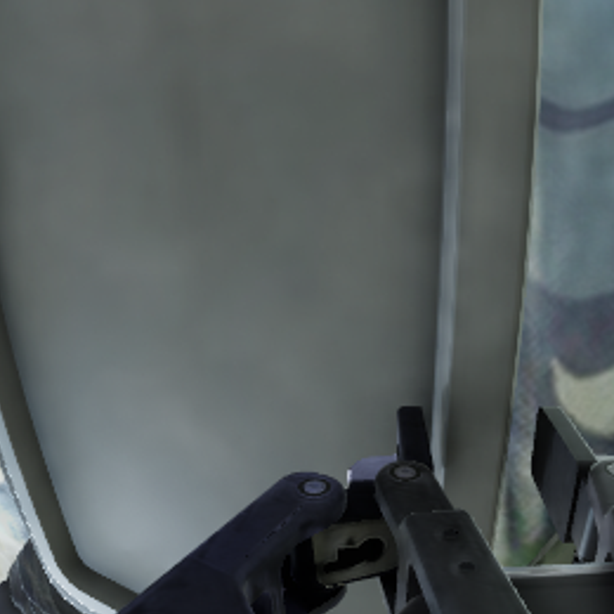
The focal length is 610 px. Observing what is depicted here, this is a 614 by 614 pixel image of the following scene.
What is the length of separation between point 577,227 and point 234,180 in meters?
0.144

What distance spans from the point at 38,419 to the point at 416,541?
9.72 inches

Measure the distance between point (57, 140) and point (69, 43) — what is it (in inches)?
1.41

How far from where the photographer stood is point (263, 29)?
6.16 inches

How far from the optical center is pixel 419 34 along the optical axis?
0.138 m

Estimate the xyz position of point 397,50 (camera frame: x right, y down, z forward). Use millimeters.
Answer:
(21, -64, 141)

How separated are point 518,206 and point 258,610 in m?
0.098

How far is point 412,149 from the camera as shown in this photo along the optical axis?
0.486ft

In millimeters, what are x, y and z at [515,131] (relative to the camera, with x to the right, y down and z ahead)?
(44, -39, 123)

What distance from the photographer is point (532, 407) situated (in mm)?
248

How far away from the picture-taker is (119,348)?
0.228 meters

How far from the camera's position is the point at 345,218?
16.3cm

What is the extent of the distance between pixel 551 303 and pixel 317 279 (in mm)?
120

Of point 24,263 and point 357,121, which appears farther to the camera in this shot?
point 24,263

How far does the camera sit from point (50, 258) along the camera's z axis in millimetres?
232

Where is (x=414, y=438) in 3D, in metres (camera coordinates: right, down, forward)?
(0.025, 0.031, 0.139)

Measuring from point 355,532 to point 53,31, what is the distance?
0.633 feet

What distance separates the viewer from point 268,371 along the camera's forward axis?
0.637 feet

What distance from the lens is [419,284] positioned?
159mm
